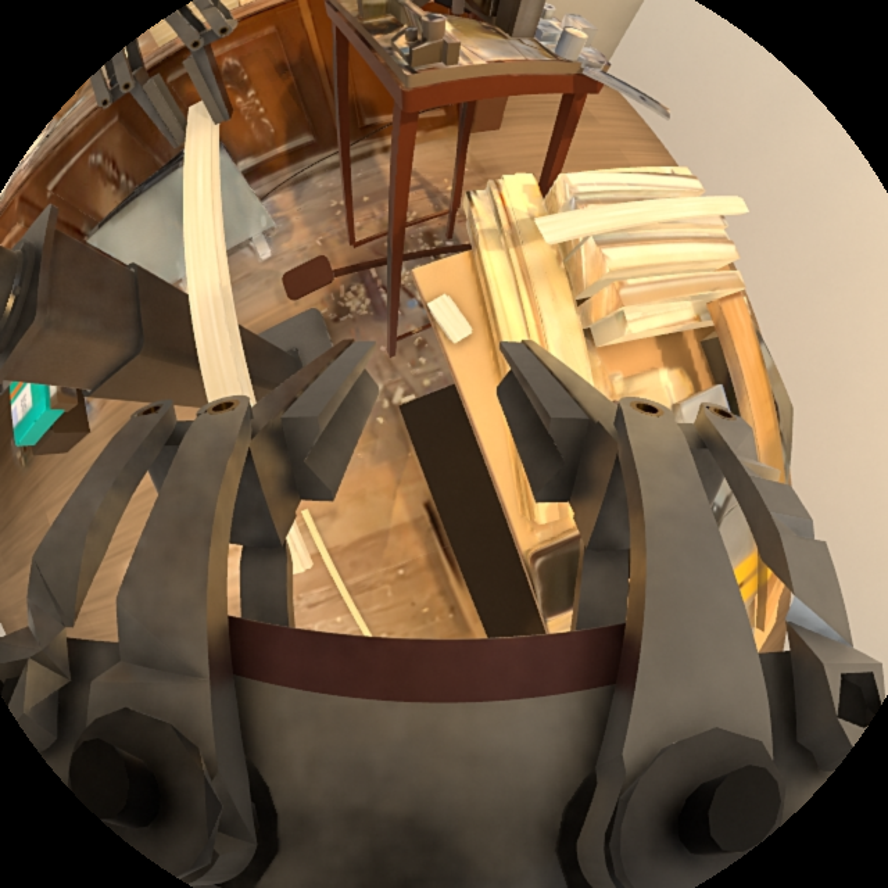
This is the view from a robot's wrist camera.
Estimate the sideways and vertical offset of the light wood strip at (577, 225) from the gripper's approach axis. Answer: Right: 0.112m, up: 0.076m.
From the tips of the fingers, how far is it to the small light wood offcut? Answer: 0.226m.
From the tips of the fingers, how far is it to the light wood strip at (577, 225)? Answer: 0.219m.
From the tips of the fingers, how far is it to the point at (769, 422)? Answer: 0.380m.
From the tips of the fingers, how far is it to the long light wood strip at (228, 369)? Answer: 0.113m.
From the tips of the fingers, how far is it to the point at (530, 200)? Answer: 0.304m.
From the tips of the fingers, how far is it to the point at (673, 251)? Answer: 0.317m.
